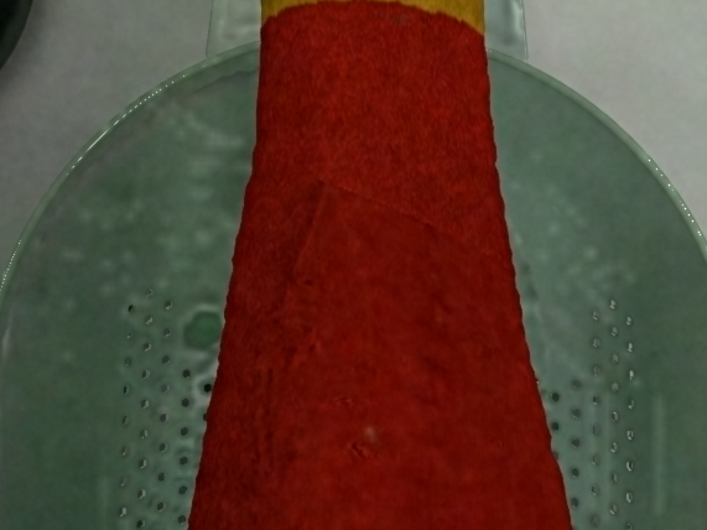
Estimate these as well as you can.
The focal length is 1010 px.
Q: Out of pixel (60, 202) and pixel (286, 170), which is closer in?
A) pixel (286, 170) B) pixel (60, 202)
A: A) pixel (286, 170)
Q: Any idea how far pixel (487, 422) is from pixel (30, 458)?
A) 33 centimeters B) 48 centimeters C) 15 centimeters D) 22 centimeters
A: C) 15 centimeters
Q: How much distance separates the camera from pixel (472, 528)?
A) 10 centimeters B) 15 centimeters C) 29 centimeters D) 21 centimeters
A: B) 15 centimeters
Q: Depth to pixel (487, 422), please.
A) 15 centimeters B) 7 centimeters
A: A) 15 centimeters
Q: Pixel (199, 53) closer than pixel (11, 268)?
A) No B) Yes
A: A) No
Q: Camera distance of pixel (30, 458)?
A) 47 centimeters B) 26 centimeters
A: B) 26 centimeters
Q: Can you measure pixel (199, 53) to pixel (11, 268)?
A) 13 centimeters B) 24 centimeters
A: A) 13 centimeters
